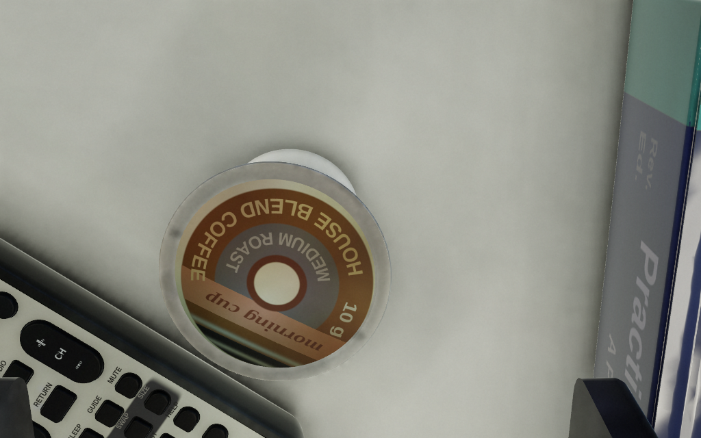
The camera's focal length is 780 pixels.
Query: depth of the small cup located at (265, 235)
Give it in inches. Format: JSON
Result: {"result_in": 6.2}
Query: How far is the small cup located at (265, 235) away from point (441, 48)? Give it in inches. Format: JSON
Result: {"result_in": 2.7}
Query: Tell me the distance between point (543, 232) and point (166, 113). Give it in inches. Format: JSON
Result: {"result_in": 4.0}
Query: What is the true 3D distance from point (248, 33) to point (625, 99)? Give it in inches. Format: JSON
Result: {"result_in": 3.7}
